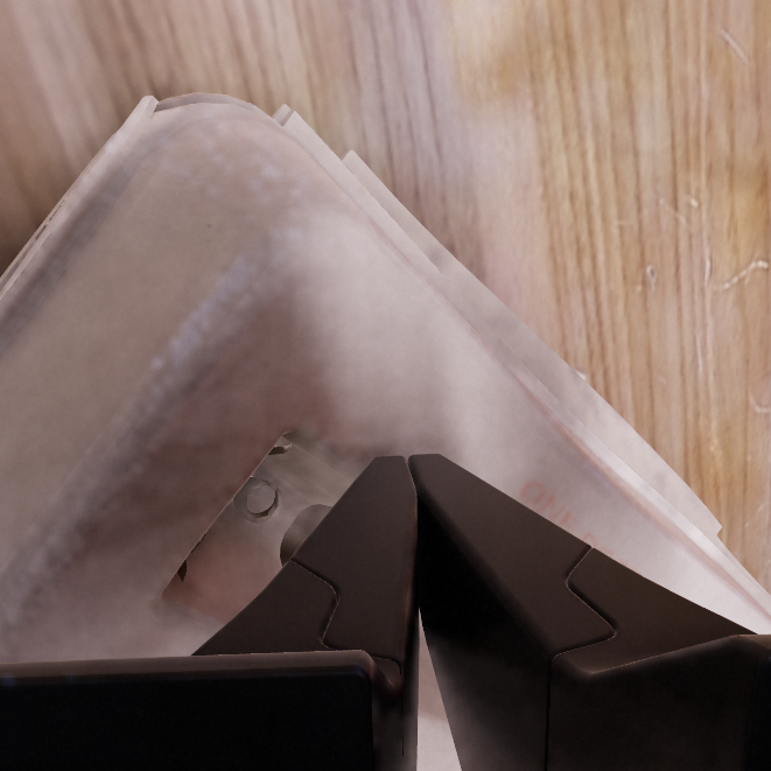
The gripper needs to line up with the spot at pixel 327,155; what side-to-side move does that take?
left by 10 millimeters

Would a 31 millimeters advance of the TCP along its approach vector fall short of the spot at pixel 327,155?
yes

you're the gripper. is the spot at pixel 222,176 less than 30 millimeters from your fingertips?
no

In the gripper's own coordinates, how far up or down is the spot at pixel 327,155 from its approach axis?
up by 38 millimeters

